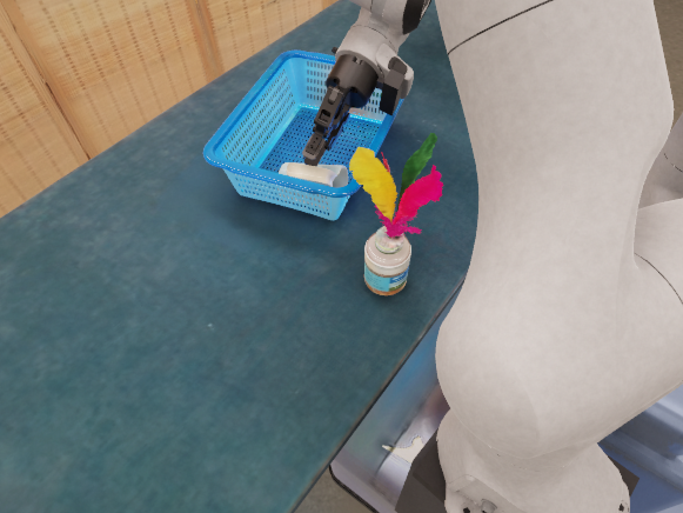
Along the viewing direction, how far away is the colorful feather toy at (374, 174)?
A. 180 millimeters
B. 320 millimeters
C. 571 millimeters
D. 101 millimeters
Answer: C
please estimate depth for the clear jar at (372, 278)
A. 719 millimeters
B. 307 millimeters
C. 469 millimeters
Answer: A
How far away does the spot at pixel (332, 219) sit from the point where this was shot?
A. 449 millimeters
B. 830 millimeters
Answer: B
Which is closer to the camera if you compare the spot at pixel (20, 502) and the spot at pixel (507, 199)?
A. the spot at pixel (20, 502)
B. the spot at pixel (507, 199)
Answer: B
